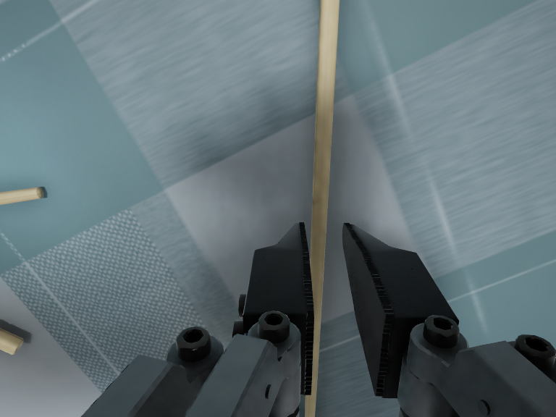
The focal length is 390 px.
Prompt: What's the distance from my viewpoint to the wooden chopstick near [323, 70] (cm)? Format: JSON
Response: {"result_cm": 11.7}

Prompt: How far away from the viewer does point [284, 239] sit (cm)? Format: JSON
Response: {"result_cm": 10.7}

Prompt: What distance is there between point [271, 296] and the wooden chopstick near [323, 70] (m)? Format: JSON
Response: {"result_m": 0.073}

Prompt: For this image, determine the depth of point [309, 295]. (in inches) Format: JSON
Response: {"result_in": 3.1}

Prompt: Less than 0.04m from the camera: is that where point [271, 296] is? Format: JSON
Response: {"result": false}

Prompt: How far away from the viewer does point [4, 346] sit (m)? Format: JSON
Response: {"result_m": 0.152}

